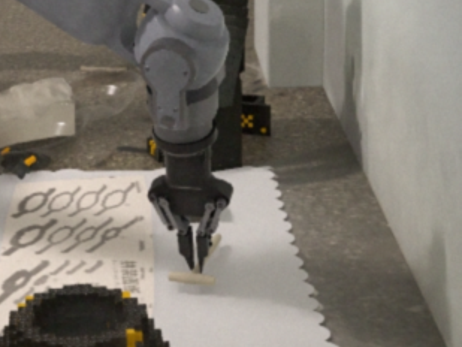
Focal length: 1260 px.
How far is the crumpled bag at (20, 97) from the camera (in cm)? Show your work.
Actual span ≈ 5.4 cm
Endpoints: (18, 83), (23, 117)
Span in pixels = sqrt((23 - 18)^2 + (117 - 83)^2) = 34 px
Distance from the camera = focal length * actual span / span in pixels = 1260 * 5.4 / 34 = 200.1 cm
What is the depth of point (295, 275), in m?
1.464
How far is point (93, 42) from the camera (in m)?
1.309
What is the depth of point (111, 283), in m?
1.462
